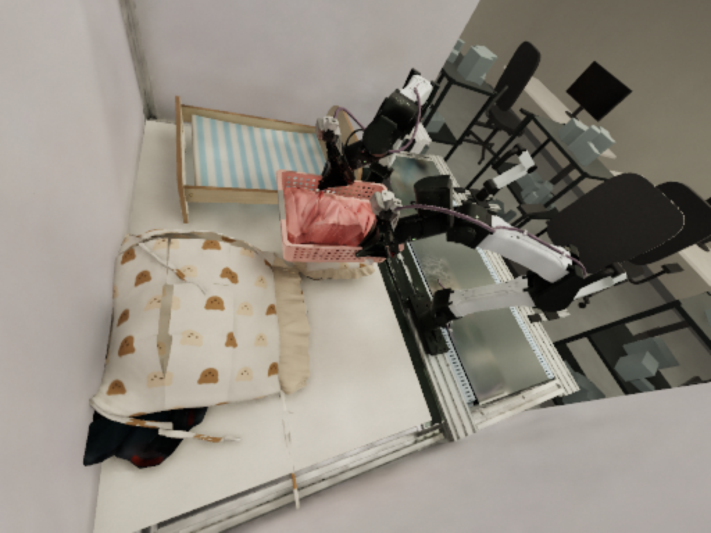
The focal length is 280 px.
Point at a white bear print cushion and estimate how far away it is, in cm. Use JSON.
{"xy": [240, 335], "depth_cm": 60.1}
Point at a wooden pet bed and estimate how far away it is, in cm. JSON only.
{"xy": [252, 165], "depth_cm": 89.8}
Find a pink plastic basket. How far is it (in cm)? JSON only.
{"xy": [333, 249], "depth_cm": 63.0}
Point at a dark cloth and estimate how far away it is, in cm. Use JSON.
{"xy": [109, 432], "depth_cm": 46.8}
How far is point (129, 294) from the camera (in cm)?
56.8
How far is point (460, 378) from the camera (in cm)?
86.1
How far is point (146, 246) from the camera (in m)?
0.60
